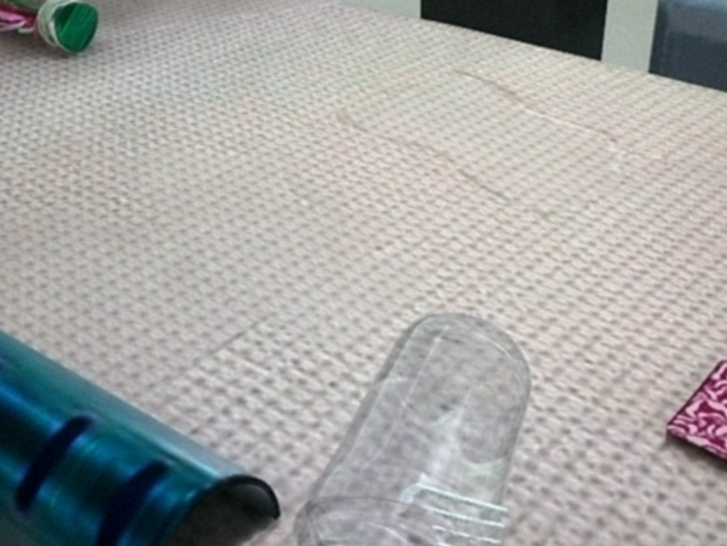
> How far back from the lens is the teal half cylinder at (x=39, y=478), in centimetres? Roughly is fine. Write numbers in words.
thirty-four centimetres
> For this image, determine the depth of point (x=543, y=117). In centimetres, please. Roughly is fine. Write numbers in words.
sixty-four centimetres
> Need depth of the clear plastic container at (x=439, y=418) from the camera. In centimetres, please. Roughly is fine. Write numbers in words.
thirty-two centimetres
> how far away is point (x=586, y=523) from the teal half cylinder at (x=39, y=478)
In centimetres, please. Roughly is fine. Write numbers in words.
nineteen centimetres
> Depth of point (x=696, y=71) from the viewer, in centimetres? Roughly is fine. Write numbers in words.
eighty-seven centimetres
